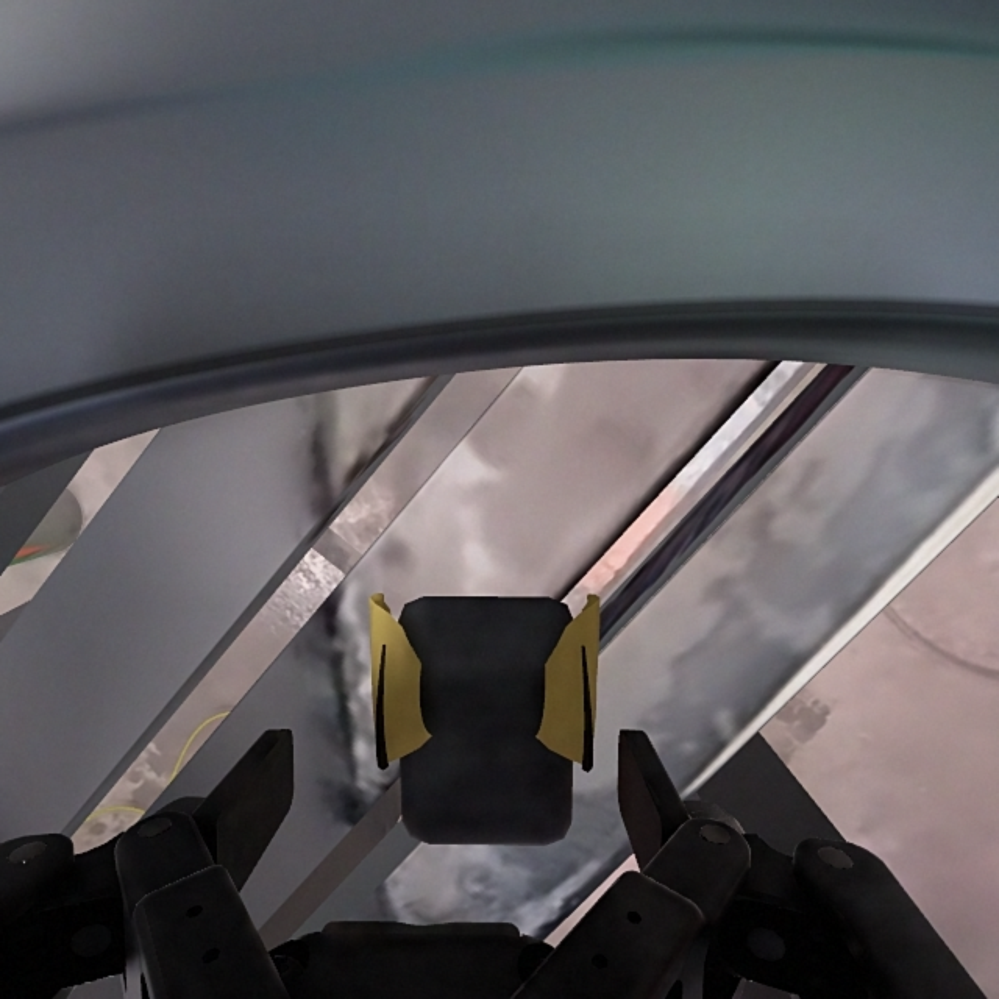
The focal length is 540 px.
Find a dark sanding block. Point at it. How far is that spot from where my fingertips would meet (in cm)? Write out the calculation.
Where the fingertips would meet: at (459, 739), depth ~ 15.7 cm
Dark sanding block: at (451, 681), depth ~ 14.5 cm
Forward = object depth - fingertip depth = 14.5 - 15.7 = -1.2 cm
Right of the fingertips ~ -0.1 cm
Down from the fingertips ~ -2.1 cm
Total distance = sqrt(forward**2 + right**2 + down**2) = sqrt((-1.2)**2 + (-0.1)**2 + (-2.1)**2) = 2.4 cm
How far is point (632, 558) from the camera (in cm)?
56.8
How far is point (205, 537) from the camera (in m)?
0.16
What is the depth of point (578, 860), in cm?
17.0
